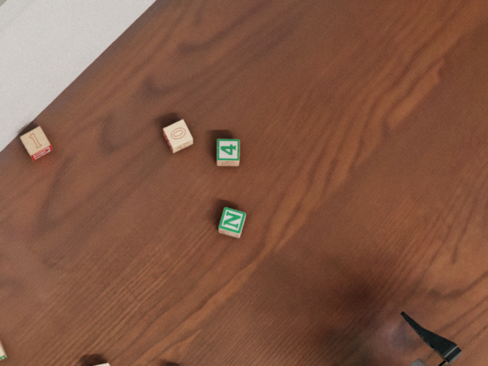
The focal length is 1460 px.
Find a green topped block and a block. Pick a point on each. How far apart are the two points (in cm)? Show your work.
Green topped block: pixel (225, 155), depth ≈ 189.7 cm
Block: pixel (233, 219), depth ≈ 187.8 cm
Difference in the image plane ≈ 8.4 cm
Depth difference = 189.7 - 187.8 = 1.9 cm
Distance = √(difference in the image plane² + depth difference²) = √(8.4² + 1.9²) = 8.6 cm
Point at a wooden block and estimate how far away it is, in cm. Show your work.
Location: (39, 140)
Opposite edges: (26, 149), (46, 137)
Size in pixels = √((46 - 26)² + (149 - 137)²) = 23 px
True size ≈ 3.0 cm
Depth = focal length · true size / size in pixels = 1460 · 3.0 / 23 = 190.4 cm
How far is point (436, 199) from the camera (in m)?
1.92
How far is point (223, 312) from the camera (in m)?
1.88
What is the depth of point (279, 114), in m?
1.94
